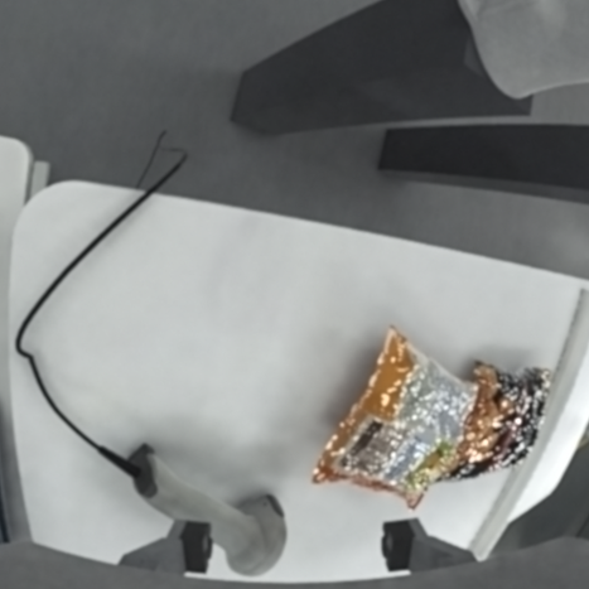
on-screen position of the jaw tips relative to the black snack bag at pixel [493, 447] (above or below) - below
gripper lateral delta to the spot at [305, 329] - 1.0cm right
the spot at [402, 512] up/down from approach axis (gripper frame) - 21.8cm down
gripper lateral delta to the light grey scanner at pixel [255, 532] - 3.1cm left
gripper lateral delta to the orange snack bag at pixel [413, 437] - 10.7cm right
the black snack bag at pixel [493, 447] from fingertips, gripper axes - 25.9cm right; 10.8cm down; 30.3cm forward
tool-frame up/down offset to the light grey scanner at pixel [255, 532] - 9.8cm down
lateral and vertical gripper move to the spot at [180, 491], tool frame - 8.2cm left; 4.7cm down
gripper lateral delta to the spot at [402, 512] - 15.5cm right
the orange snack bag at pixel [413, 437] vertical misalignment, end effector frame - 3.3cm down
